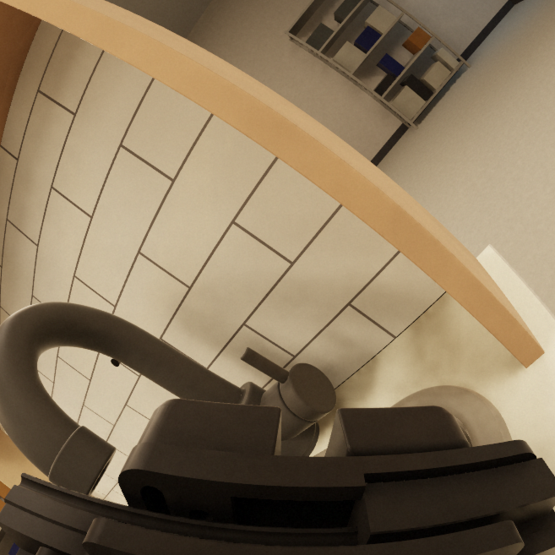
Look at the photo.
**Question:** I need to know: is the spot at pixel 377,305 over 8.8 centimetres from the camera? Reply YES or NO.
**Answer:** YES

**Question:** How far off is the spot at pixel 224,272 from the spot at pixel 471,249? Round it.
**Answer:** approximately 139 centimetres

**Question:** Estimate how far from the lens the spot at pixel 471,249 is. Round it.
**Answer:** approximately 128 centimetres

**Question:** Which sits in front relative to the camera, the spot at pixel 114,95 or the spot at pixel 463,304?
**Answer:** the spot at pixel 463,304

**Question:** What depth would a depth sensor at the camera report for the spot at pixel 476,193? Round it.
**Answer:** approximately 147 centimetres

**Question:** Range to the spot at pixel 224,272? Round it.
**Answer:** approximately 18 centimetres

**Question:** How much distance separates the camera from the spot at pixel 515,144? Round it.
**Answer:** approximately 134 centimetres

